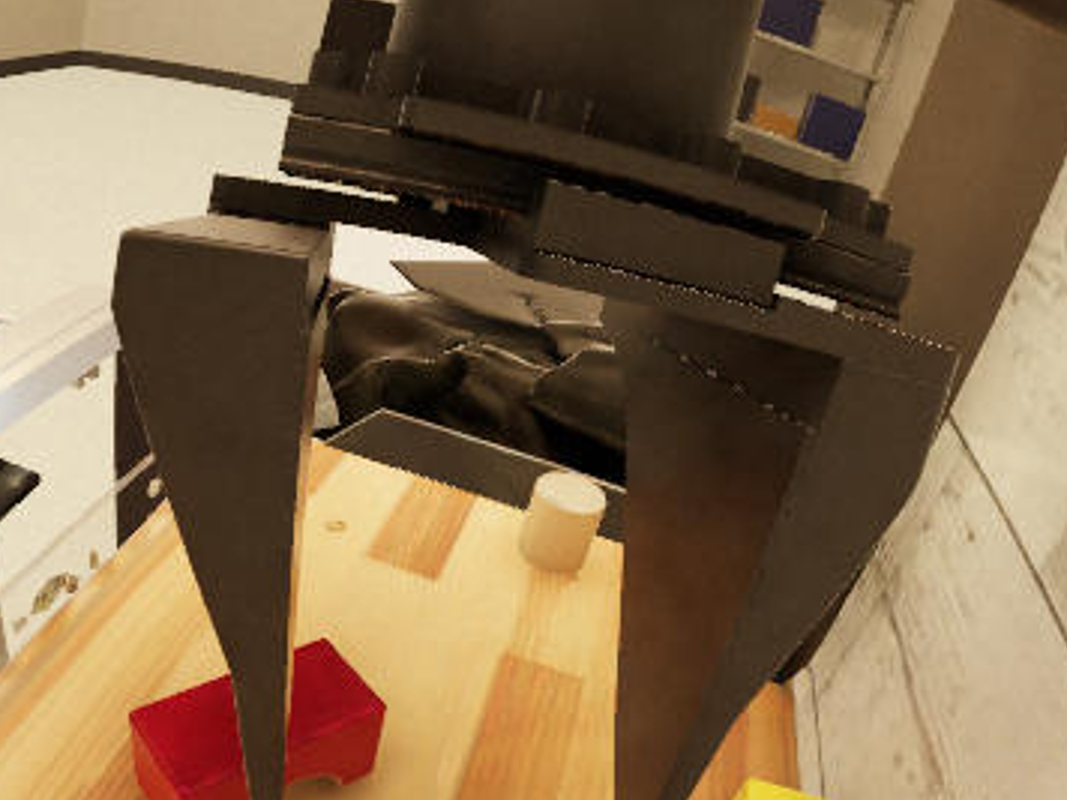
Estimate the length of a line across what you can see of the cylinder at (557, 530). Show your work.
Real span ~ 3.9 cm
Edge pixels: (544, 571), (576, 476)
Apparent span = sqrt((576 - 544)**2 + (571 - 476)**2) = 100 px
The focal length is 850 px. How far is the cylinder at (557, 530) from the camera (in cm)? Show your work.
Distance from the camera = focal length * real span / apparent span = 850 * 3.9 / 100 = 33.1 cm
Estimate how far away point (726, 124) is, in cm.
11.6
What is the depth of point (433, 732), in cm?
24.8
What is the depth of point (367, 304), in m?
0.500
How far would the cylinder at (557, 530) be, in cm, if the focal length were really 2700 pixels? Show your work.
Distance from the camera = focal length * real span / apparent span = 2700 * 3.9 / 100 = 105.3 cm
